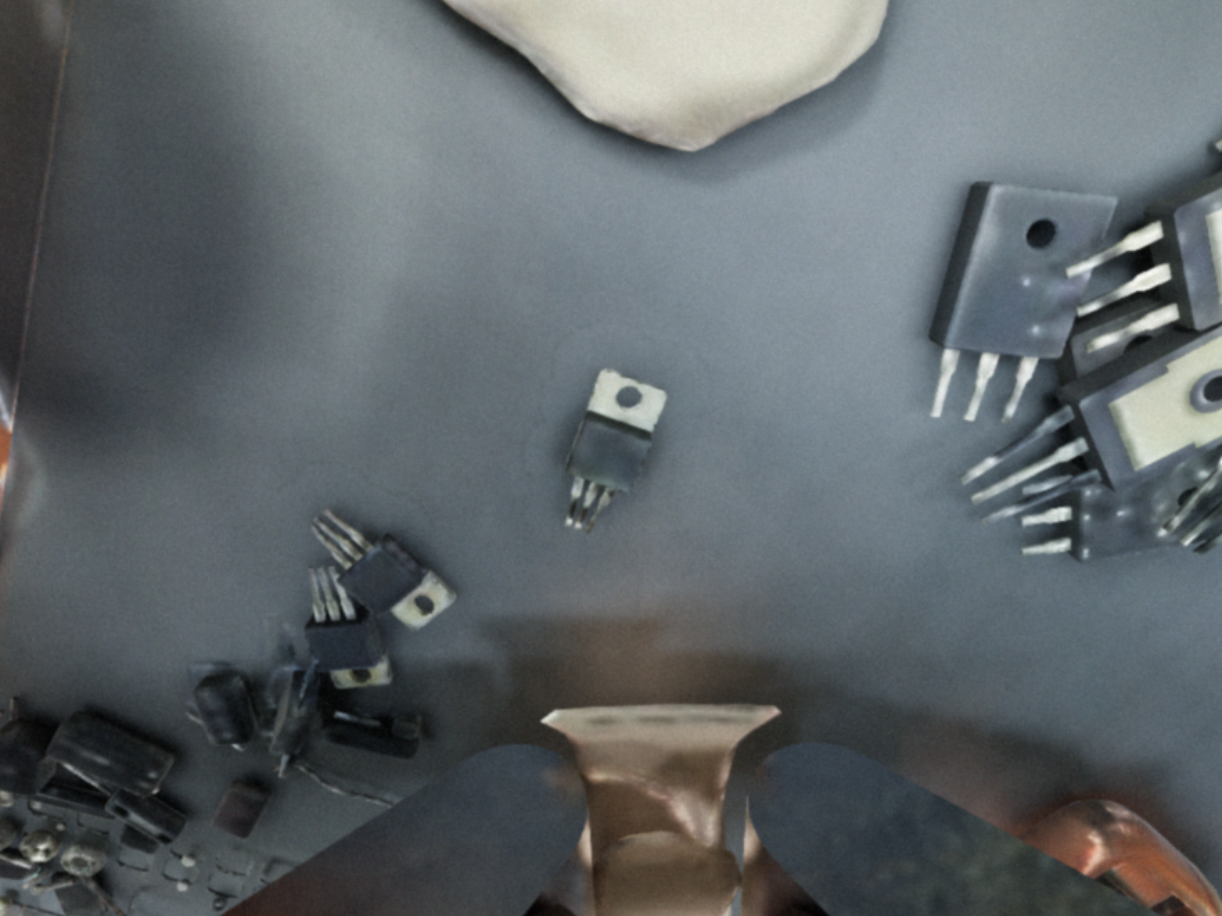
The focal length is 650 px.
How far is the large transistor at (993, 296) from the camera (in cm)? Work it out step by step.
Real span: about 1.7 cm
Opposite edges: (943, 282), (1074, 320)
Span in pixels = sqrt((1074 - 943)^2 + (320 - 282)^2) = 136 px
Distance = focal length * real span / span in pixels = 650 * 1.7 / 136 = 8.1 cm
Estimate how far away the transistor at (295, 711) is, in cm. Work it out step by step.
Real span: about 1.8 cm
Opposite edges: (283, 778), (304, 670)
Span in pixels = sqrt((304 - 283)^2 + (778 - 670)^2) = 110 px
Distance = focal length * real span / span in pixels = 650 * 1.8 / 110 = 10.6 cm
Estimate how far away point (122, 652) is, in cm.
11.2
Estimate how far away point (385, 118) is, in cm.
8.1
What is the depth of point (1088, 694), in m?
0.114
